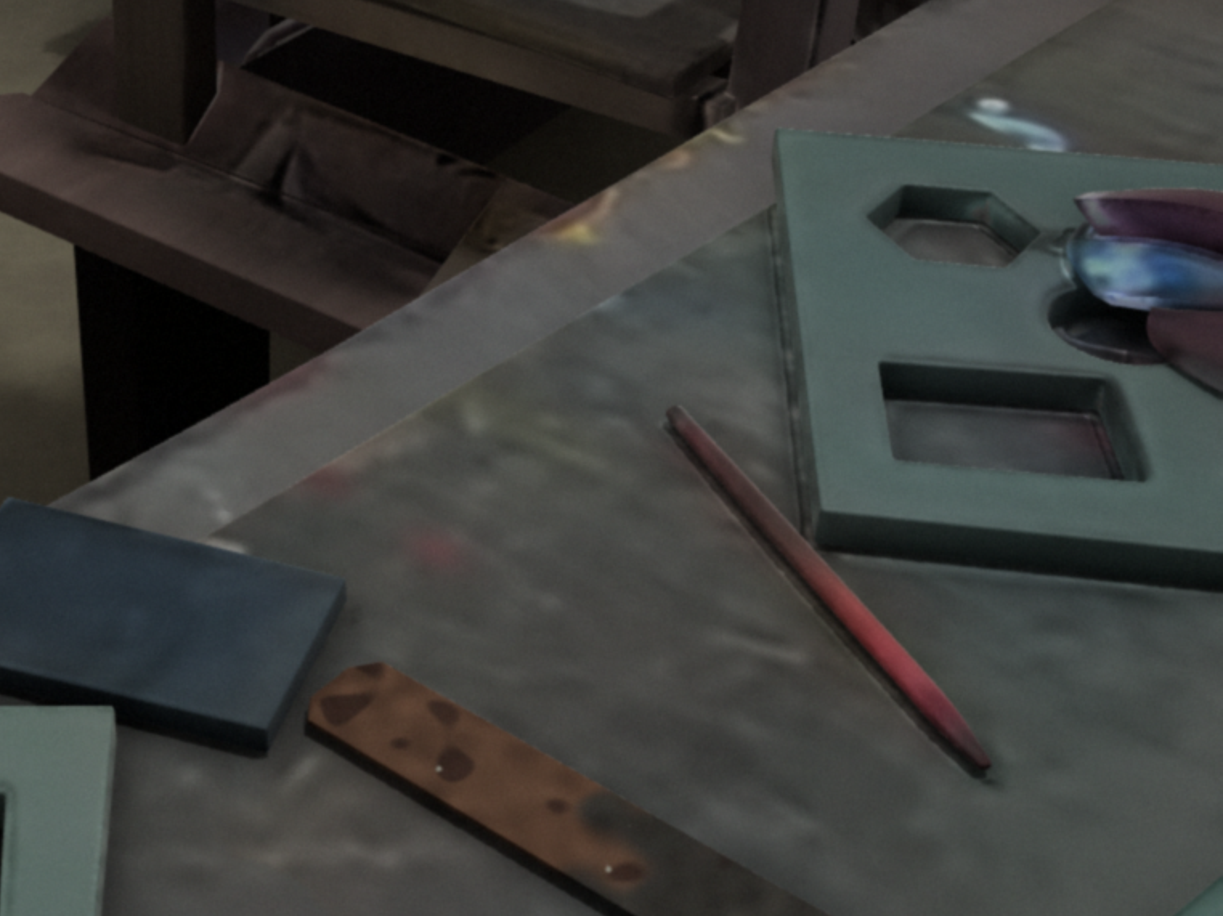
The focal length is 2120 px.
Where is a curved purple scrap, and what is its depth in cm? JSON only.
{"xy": [1130, 243], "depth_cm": 41.0}
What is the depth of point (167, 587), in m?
0.332
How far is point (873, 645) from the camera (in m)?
0.330
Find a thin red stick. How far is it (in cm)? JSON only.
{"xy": [894, 661], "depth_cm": 32.7}
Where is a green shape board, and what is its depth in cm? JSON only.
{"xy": [907, 323], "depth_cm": 39.4}
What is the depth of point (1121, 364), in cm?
38.7
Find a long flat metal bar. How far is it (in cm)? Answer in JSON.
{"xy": [721, 908], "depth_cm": 28.9}
